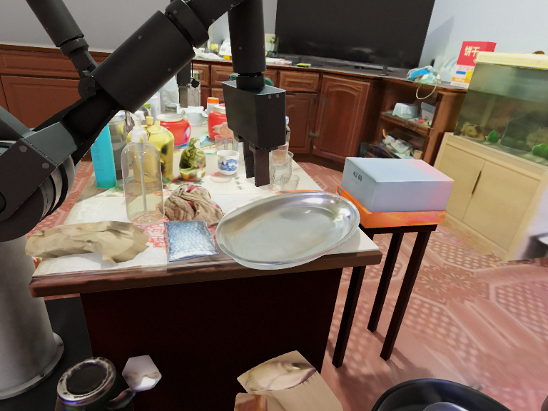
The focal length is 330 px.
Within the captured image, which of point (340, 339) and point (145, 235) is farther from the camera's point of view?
point (340, 339)

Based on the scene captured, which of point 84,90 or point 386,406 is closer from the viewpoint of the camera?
point 386,406

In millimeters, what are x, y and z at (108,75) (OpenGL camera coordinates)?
(-178, 139, -357)

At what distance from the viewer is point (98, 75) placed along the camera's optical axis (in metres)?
0.359

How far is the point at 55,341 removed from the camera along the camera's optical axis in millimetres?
971

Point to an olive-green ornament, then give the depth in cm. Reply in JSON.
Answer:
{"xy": [190, 159], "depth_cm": 88.0}

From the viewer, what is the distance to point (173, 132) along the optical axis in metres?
1.133

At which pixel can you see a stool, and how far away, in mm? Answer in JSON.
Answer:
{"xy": [393, 245], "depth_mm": 1020}

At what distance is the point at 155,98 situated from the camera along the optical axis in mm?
1401

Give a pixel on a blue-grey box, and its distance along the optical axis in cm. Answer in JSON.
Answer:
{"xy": [363, 183], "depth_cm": 80.2}

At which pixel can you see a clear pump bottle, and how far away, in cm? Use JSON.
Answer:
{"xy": [137, 208], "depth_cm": 64.2}

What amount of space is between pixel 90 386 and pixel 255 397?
0.295 m

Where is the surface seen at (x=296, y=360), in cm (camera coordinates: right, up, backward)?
(4.9, -33.7, -72.5)

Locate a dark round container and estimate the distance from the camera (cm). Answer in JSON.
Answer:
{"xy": [97, 387], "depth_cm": 56.5}

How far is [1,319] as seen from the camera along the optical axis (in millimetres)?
756

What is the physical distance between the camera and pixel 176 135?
1.141 meters

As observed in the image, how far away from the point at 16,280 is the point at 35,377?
11.71 inches

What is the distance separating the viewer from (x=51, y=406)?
2.676ft

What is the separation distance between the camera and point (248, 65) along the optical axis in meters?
0.454

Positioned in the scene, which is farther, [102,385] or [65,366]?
[65,366]

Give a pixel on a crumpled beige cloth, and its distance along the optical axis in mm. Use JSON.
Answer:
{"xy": [52, 242], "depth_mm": 545}

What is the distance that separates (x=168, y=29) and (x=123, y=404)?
584mm

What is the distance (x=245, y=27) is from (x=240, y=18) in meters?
0.012
